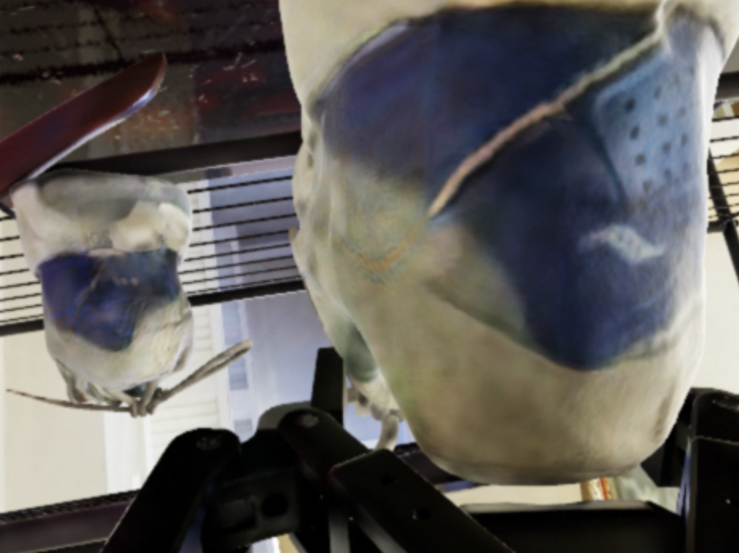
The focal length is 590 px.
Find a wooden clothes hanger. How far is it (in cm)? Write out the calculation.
Position in the image: (13, 162)
Edges: (25, 126), (51, 164)
Size in pixels = √((51 - 25)² + (164 - 126)²) = 46 px
Physical size ≈ 2.2 cm
Depth = focal length · physical size / size in pixels = 590 · 2.2 / 46 = 28.2 cm
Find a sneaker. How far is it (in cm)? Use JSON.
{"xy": [101, 238], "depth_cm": 27.4}
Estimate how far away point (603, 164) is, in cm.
7.5
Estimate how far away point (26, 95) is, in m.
0.455
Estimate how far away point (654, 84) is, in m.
0.076
